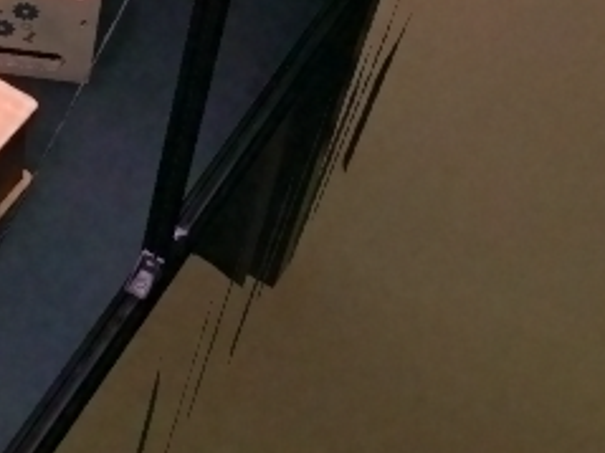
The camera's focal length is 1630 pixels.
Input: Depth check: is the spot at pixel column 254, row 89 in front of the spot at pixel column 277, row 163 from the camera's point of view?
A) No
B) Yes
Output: B) Yes
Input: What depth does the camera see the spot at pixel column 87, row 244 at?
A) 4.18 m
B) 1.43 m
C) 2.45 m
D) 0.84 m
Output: B) 1.43 m
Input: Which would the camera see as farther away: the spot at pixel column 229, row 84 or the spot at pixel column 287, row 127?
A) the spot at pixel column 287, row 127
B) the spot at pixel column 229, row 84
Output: A) the spot at pixel column 287, row 127
